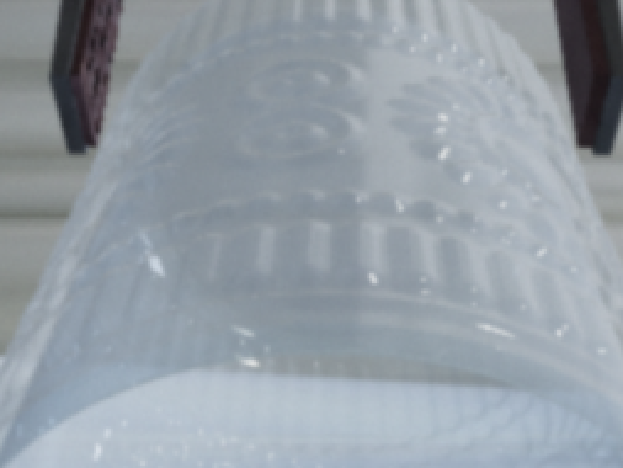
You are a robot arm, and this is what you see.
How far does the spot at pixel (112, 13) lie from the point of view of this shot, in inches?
9.9 inches
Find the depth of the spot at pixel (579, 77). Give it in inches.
9.3 inches
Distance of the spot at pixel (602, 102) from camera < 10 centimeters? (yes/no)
No
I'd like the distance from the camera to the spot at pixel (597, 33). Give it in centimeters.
23.0 centimeters
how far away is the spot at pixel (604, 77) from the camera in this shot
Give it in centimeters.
22.3 centimeters
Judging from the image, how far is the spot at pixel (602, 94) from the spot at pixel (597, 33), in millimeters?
13 millimeters
